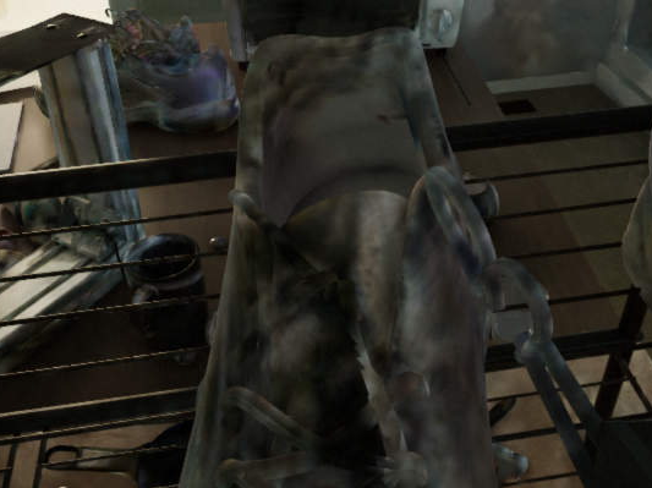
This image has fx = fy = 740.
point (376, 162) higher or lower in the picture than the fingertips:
Higher.
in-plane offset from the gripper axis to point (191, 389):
Left: 82 mm and down: 149 mm.
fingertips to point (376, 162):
Right: 26 mm, up: 18 mm and forward: 192 mm.
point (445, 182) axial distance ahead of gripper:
33 mm.
